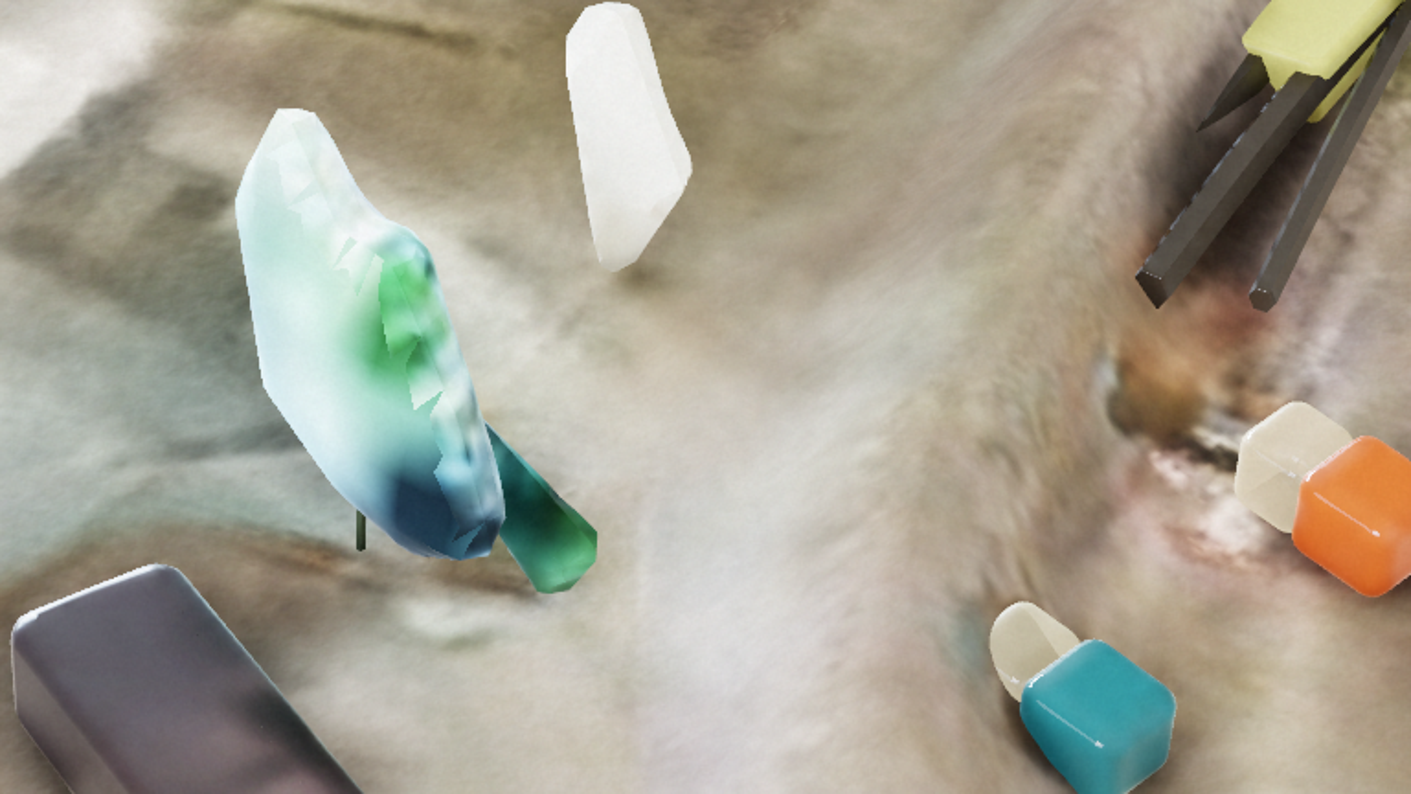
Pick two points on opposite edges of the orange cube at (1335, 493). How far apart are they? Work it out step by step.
Real span ≈ 1.8 cm
Opposite edges: (1297, 548), (1374, 437)
Span in pixels = √((1374 - 1297)² + (548 - 437)²) = 135 px
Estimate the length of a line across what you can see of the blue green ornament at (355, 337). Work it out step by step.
Real span ≈ 5.7 cm
Opposite edges: (250, 160), (485, 554)
Span in pixels = √((485 - 250)² + (554 - 160)²) = 459 px
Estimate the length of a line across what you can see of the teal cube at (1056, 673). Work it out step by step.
Real span ≈ 2.8 cm
Opposite edges: (999, 616), (1154, 771)
Span in pixels = √((1154 - 999)² + (771 - 616)²) = 219 px
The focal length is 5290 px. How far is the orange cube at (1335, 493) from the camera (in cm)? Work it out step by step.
Depth = focal length × real span / span in pixels = 5290 × 1.8 / 135 = 70.5 cm
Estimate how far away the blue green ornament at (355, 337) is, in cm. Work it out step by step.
Depth = focal length × real span / span in pixels = 5290 × 5.7 / 459 = 65.7 cm
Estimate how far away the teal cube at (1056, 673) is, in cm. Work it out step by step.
Depth = focal length × real span / span in pixels = 5290 × 2.8 / 219 = 67.6 cm
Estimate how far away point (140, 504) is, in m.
0.69
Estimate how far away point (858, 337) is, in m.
0.71
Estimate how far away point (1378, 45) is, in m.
0.77
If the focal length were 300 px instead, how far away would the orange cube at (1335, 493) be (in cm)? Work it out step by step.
Depth = focal length × real span / span in pixels = 300 × 1.8 / 135 = 4.0 cm
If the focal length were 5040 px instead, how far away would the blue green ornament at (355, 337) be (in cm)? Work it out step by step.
Depth = focal length × real span / span in pixels = 5040 × 5.7 / 459 = 62.6 cm
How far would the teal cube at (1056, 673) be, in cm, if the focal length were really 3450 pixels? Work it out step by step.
Depth = focal length × real span / span in pixels = 3450 × 2.8 / 219 = 44.1 cm
